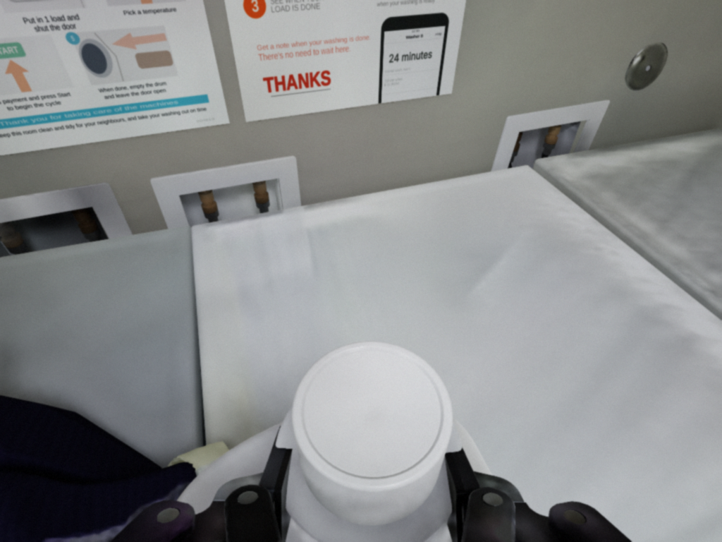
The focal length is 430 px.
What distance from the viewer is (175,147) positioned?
2.494 ft

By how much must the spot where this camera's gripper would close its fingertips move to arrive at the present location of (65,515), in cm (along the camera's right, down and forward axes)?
(-21.5, 11.0, 14.5)

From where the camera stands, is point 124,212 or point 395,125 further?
point 395,125

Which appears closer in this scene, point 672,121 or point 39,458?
point 39,458

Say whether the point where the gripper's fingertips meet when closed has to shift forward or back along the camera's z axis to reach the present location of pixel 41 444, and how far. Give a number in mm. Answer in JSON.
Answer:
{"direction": "forward", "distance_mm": 202}

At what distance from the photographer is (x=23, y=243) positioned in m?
0.808

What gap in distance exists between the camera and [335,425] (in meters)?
0.118

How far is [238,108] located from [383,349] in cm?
72.9

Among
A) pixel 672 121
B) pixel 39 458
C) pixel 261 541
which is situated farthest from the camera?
pixel 672 121

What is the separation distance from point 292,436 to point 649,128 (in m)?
1.377

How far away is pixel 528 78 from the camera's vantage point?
3.034 feet

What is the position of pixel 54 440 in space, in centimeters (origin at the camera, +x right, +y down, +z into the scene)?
(-27.1, 15.0, 37.7)

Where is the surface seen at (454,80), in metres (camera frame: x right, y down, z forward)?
(0.190, -0.387, 0.866)

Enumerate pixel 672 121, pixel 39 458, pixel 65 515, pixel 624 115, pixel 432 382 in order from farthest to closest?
pixel 672 121 → pixel 624 115 → pixel 39 458 → pixel 65 515 → pixel 432 382

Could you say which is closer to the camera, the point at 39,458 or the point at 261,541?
the point at 261,541

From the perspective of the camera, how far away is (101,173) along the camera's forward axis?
0.745 m

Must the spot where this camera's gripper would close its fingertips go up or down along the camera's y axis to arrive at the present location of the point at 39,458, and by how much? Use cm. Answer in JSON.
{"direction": "down", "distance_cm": 8.7}

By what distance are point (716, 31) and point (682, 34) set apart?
0.361ft

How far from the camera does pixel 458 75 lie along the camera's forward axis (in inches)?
33.91

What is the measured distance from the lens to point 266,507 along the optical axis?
108 millimetres

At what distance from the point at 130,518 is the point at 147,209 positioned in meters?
0.626

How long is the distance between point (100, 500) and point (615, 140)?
1319mm

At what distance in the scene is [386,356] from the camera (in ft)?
0.437

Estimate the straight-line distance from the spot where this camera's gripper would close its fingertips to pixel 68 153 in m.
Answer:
0.777

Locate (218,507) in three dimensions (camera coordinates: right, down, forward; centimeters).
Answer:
(-3.9, 6.5, 11.7)

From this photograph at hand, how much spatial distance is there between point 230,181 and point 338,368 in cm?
77.2

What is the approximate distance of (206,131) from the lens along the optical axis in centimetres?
76.0
